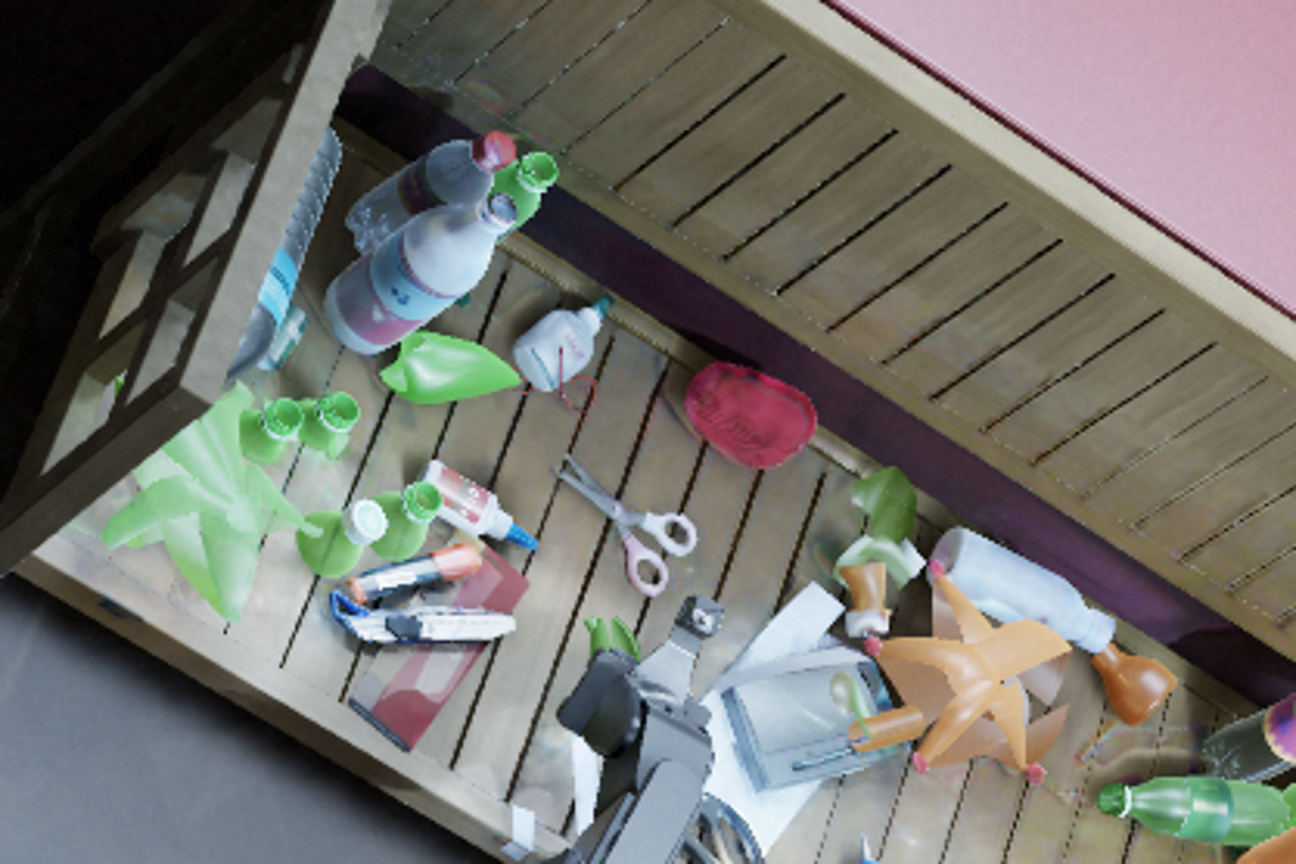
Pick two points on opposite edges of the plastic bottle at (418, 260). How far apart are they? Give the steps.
Real span ≈ 6.8 cm
Endpoints: (395, 230), (451, 304)
Span in the image = √((451 − 395)² + (304 − 230)²) = 93 px
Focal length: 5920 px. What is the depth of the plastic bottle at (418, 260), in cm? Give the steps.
Distance from the camera = focal length × real span / span in the image = 5920 × 6.8 / 93 = 432.9 cm
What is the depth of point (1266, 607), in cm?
470.6
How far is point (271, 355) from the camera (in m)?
4.423
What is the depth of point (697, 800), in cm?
426.7
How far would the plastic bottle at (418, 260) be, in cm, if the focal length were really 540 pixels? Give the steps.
Distance from the camera = focal length × real span / span in the image = 540 × 6.8 / 93 = 39.5 cm
